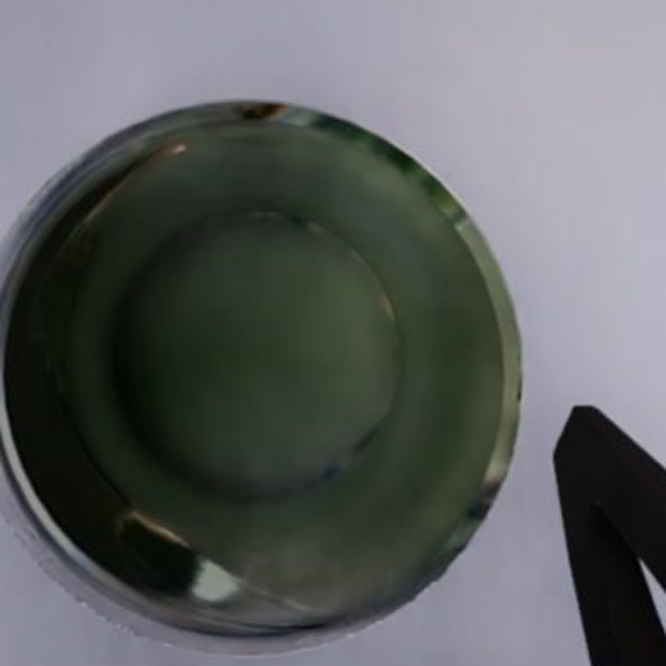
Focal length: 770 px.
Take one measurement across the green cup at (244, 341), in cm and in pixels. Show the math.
Physical size ≈ 7.5 cm
Edges: (244, 99), (244, 657)
Apparent size = 657 − 99 = 558 px
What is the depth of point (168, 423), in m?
0.18
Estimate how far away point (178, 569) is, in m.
0.12
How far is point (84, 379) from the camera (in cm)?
15.4
